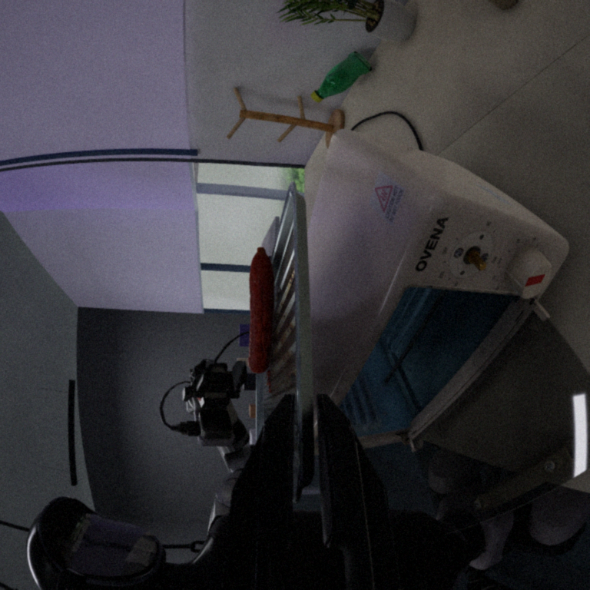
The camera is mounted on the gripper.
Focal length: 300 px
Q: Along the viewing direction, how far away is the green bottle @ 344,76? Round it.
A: 52 centimetres
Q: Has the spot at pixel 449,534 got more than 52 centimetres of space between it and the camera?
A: no
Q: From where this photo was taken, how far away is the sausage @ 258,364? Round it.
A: 21 centimetres
